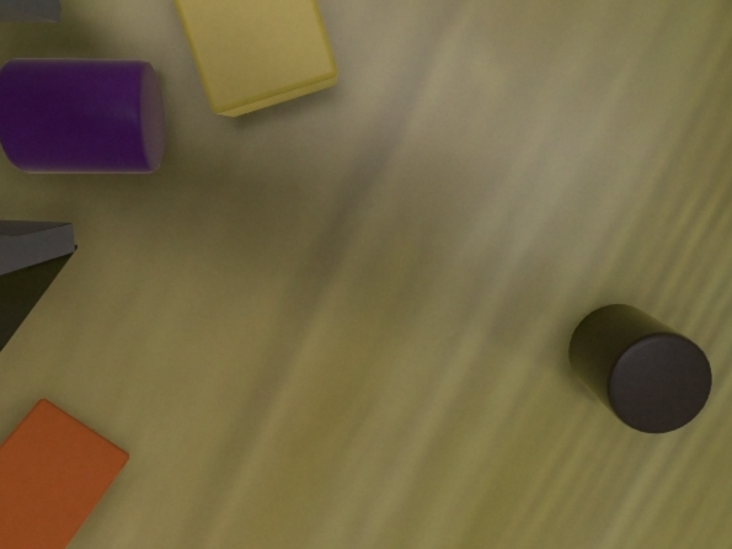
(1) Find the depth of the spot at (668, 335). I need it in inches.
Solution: 7.1 inches.
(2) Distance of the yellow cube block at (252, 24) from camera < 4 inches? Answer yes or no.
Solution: No
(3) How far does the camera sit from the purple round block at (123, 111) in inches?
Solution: It's roughly 6.7 inches from the lens.
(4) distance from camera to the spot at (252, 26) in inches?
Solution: Estimated at 6.5 inches.
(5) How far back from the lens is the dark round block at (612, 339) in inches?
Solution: Approximately 7.5 inches.
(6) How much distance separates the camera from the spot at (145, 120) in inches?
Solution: Roughly 6.9 inches from the viewpoint.
